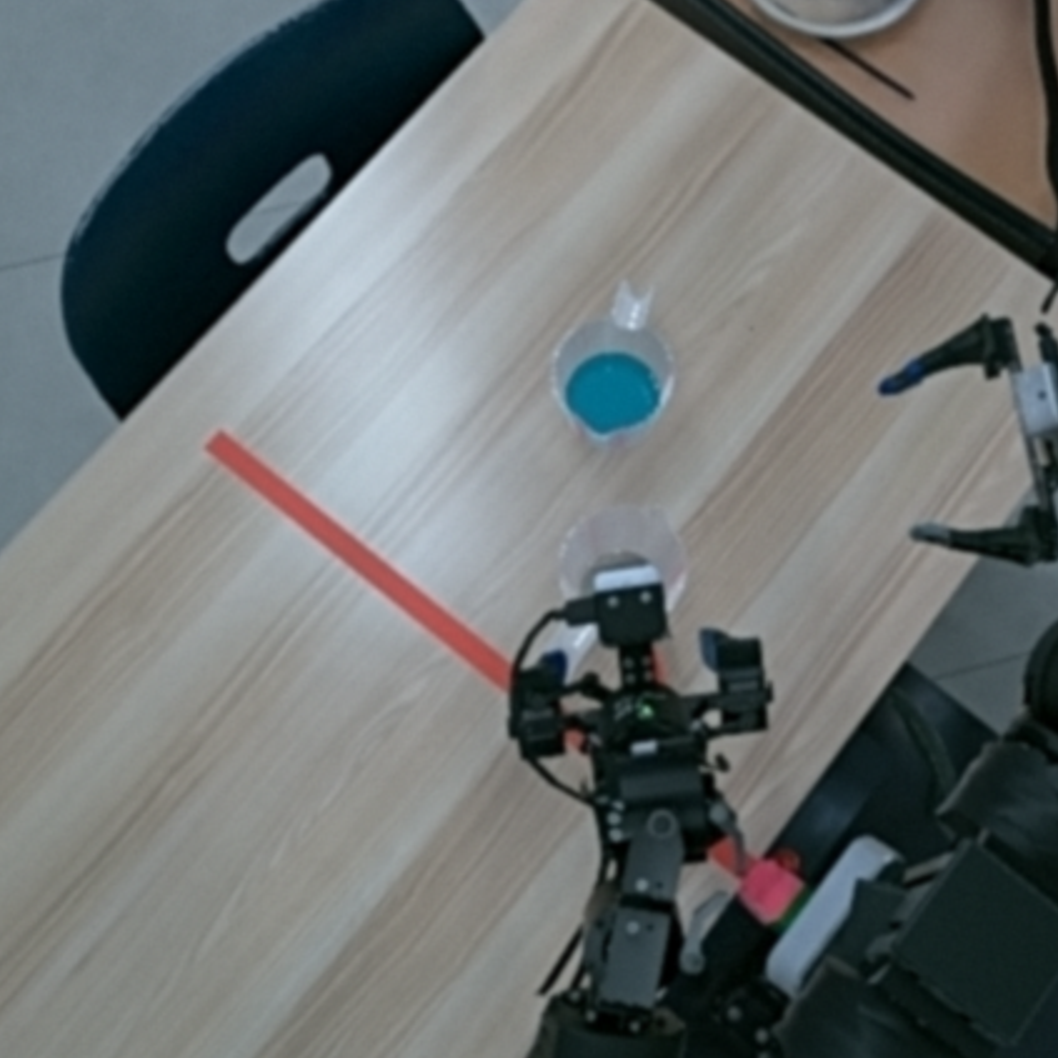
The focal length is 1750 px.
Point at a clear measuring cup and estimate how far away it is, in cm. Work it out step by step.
Location: (639, 366)
Endpoints: (569, 420), (659, 335)
Size in pixels = sqrt((659 - 569)^2 + (420 - 335)^2) = 124 px
Actual size: about 9.7 cm
Depth = focal length * actual size / size in pixels = 1750 * 9.7 / 124 = 136.9 cm
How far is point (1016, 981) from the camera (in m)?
0.77
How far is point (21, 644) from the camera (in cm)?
132.5
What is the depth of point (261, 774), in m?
1.30
